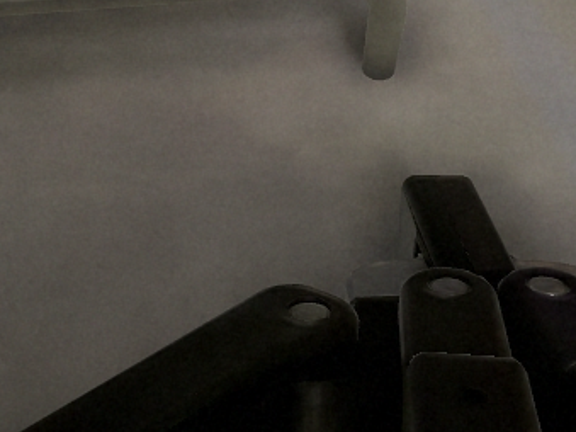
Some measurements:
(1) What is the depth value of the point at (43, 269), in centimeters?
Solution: roughly 17.4 cm
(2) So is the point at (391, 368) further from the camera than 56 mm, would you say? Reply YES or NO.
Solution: YES
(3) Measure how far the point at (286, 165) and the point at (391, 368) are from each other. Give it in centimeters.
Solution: roughly 7.7 cm
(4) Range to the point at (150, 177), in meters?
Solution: roughly 0.188 m
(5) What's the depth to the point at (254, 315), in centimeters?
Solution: roughly 11.9 cm
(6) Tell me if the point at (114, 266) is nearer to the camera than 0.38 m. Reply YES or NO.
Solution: YES
